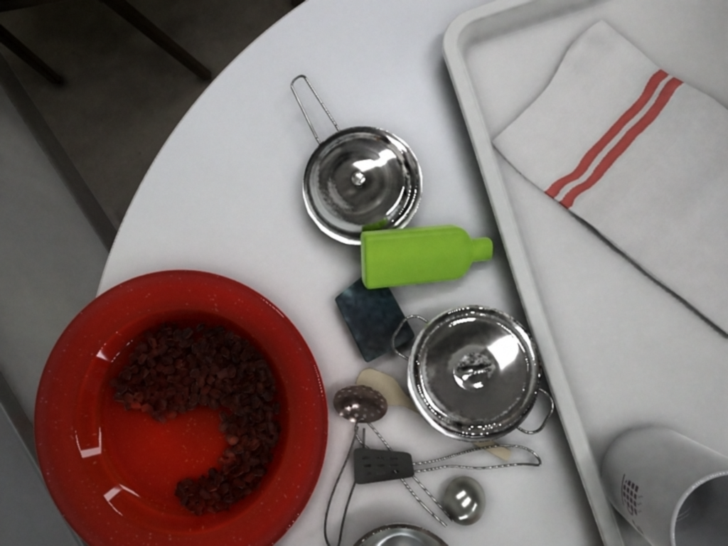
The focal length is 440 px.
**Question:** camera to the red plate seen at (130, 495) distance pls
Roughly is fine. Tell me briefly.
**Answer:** About 39 centimeters.

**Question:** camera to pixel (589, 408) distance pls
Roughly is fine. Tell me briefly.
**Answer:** About 36 centimeters.

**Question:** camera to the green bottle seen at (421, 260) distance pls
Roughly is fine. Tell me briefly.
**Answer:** About 35 centimeters.

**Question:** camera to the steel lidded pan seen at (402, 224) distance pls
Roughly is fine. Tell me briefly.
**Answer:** About 36 centimeters.

